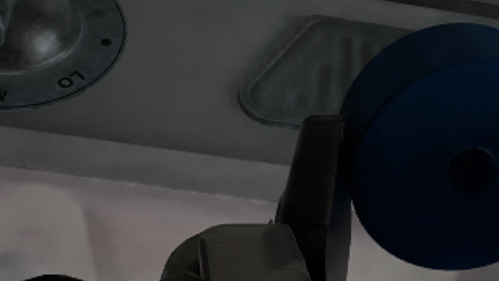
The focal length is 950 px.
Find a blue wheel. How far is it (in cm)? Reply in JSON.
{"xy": [423, 116], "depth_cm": 12.9}
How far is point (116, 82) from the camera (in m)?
0.25
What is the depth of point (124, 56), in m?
0.26
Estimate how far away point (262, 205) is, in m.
0.23
